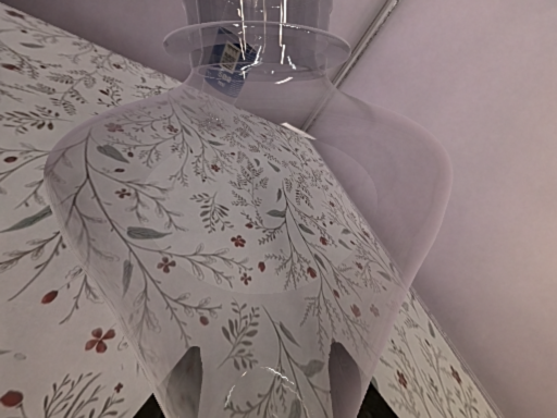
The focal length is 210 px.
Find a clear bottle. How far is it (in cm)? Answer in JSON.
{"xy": [181, 195], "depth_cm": 6.5}
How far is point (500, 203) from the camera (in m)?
0.320
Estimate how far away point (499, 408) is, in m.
0.300
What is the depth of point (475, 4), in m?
0.369
